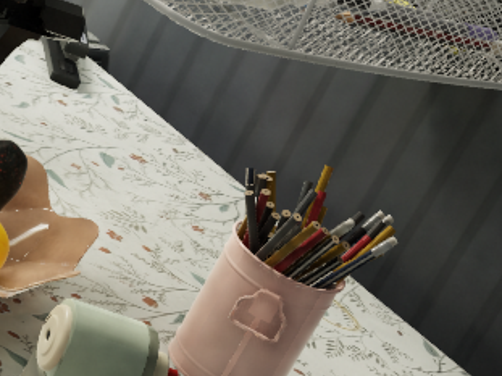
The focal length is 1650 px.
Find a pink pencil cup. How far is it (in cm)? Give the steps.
Position in the image: (215, 338)
Endpoints: (200, 292), (301, 351)
Span in pixels = √((301 - 200)² + (351 - 292)²) = 117 px
True span ≈ 8.9 cm
Distance from the camera = focal length · true span / span in pixels = 1650 · 8.9 / 117 = 125.5 cm
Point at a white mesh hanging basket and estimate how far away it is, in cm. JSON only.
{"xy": [309, 57], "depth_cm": 82.8}
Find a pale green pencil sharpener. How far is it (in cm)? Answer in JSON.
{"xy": [78, 357], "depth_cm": 107.4}
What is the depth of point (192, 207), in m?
1.594
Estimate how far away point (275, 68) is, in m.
1.760
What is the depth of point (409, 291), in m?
1.641
